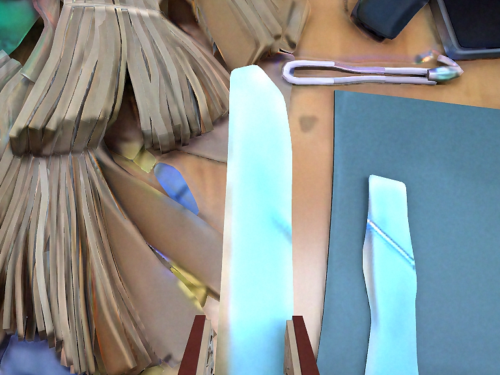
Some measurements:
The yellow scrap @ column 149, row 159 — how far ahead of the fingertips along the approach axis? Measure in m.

0.155 meters.

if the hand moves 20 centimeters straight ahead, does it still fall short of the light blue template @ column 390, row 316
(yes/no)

No.

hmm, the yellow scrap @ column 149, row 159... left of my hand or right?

Left.

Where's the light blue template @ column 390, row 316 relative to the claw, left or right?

Right.

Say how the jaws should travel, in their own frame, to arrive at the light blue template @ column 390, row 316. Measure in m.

0.087 meters right, 0.057 meters down, 0.089 meters forward.

